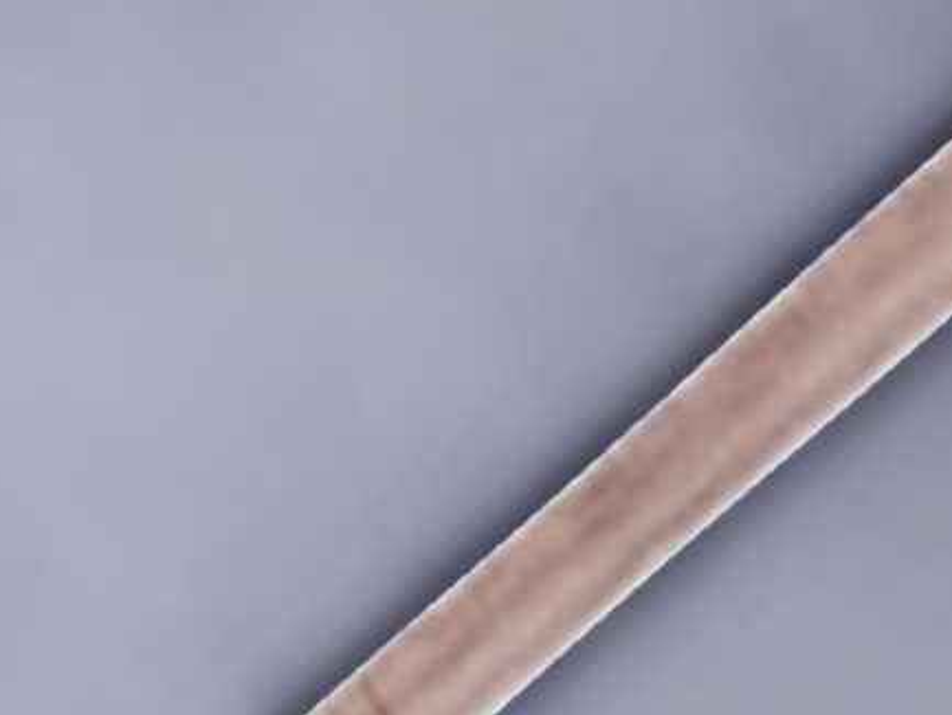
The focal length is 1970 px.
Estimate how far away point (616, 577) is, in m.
0.319
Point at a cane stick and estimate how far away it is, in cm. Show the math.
Position in the image: (469, 672)
Edge pixels: (661, 402), (743, 493)
Span in pixels = √((743 − 661)² + (493 − 402)²) = 122 px
Real span ≈ 1.9 cm
Depth = focal length × real span / span in pixels = 1970 × 1.9 / 122 = 30.7 cm
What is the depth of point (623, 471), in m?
0.319
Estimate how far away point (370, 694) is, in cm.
33.0
